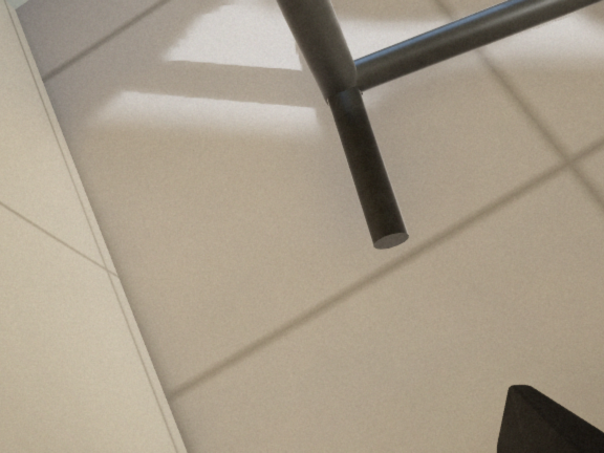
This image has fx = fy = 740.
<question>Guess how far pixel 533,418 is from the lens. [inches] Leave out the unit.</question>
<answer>4.0</answer>
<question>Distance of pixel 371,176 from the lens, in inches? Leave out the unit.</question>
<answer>25.6</answer>
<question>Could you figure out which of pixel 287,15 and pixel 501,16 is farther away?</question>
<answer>pixel 501,16</answer>
